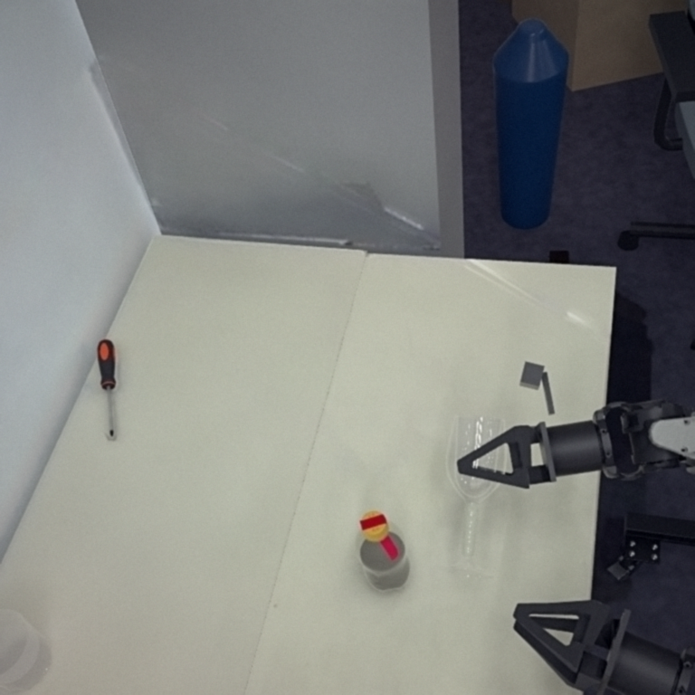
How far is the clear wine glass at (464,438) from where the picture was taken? roughly 93.3 centimetres
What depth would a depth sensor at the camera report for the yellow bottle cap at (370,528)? roughly 94.2 centimetres
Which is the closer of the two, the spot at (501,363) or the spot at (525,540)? the spot at (525,540)
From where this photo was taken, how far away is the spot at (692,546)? roughly 170.4 centimetres
